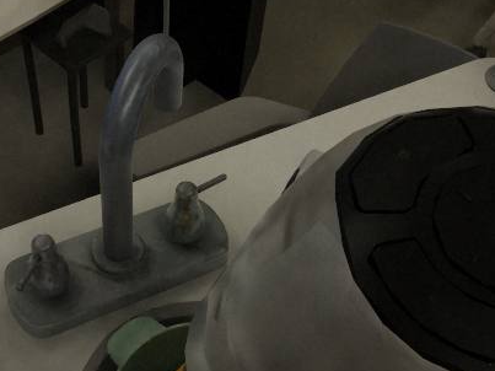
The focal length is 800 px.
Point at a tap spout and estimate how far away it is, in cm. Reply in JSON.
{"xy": [154, 63], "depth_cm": 45.3}
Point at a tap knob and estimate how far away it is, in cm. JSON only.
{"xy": [184, 225], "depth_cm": 53.6}
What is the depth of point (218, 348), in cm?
27.0
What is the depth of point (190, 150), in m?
0.951
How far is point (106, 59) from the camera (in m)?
1.834
